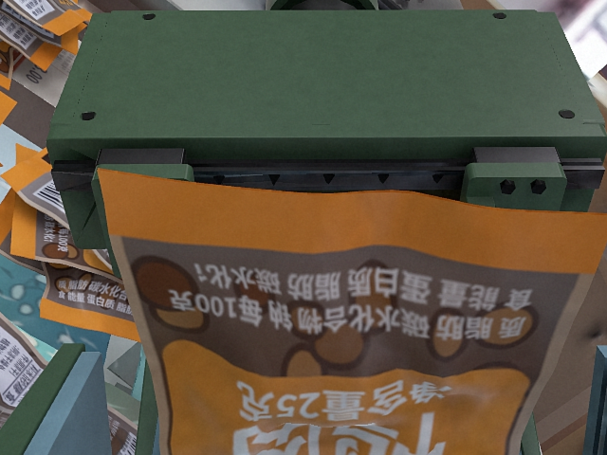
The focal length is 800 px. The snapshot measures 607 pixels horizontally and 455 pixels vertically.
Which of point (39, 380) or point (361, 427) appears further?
point (361, 427)

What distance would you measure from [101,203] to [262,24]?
0.086m

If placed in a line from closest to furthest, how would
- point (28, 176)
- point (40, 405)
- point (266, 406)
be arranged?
point (40, 405) → point (266, 406) → point (28, 176)

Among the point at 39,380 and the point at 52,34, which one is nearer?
the point at 39,380

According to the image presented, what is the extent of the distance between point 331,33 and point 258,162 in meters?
0.061

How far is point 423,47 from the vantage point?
0.249m

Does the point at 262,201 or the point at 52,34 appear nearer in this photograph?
the point at 262,201

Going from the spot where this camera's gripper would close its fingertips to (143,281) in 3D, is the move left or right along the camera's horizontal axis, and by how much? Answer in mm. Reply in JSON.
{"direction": "left", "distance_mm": 33}

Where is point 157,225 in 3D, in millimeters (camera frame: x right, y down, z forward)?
(-22, 0, 120)

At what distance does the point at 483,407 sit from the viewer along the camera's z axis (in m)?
0.138

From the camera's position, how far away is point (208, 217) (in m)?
0.118

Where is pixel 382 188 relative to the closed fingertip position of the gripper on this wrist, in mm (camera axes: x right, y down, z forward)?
(14, -41, 91)

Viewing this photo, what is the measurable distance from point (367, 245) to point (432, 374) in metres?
0.025

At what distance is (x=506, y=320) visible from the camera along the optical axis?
4.83 inches

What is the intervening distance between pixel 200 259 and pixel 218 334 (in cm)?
1.5

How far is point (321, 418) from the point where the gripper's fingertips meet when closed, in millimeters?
7

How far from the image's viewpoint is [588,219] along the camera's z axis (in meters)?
0.109

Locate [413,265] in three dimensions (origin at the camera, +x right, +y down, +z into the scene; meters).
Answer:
(0.017, 0.006, 0.121)

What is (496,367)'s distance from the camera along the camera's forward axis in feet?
0.425

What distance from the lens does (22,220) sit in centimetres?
35.7

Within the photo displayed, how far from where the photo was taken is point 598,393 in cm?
12.6

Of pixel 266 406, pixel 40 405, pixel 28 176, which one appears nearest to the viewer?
pixel 40 405

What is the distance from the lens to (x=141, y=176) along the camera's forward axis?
11.6 cm

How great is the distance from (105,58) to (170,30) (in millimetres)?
24

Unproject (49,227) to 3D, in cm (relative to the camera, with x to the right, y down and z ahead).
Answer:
(-11.5, 0.0, 36.3)

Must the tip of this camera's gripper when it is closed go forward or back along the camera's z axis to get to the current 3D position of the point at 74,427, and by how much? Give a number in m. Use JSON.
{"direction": "back", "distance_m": 0.018}

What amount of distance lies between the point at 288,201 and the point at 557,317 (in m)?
0.045
